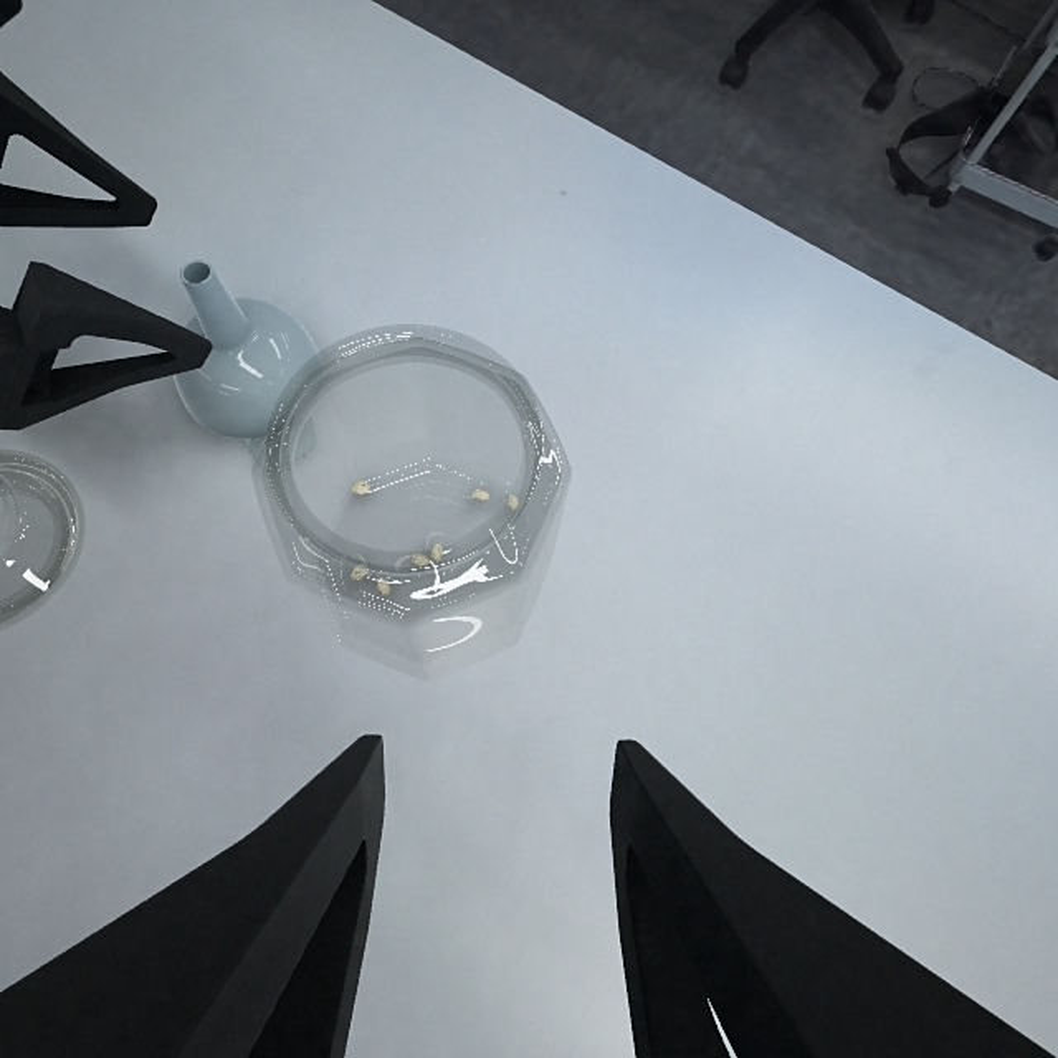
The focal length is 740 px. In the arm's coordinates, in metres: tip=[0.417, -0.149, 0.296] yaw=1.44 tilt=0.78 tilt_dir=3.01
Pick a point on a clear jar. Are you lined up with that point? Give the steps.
Clear jar: pixel (384, 389)
Going straight down, the gripper lands at: (492, 799)
Gap right in the picture ≈ -0.053 m
Gap up in the picture ≈ 0.166 m
Picture right, in the arm's axes = (cos(yaw), sin(yaw)) = (cos(1.44), sin(1.44)) = (0.130, 0.991)
Picture up, in the arm's axes = (-sin(yaw), cos(yaw)) = (-0.991, 0.130)
Move = gap right × picture right + gap up × picture up = -0.053 × (0.130, 0.991) + 0.166 × (-0.991, 0.130) = (-0.171, -0.031) m
New position = tip + move = (0.417, -0.149) + (-0.171, -0.031) = (0.246, -0.180) m
Length of the move = √((-0.171)² + (-0.031)²) = 0.174 m
Lined up (within 0.02 m)? 0.174 ≥ 0.02, so no
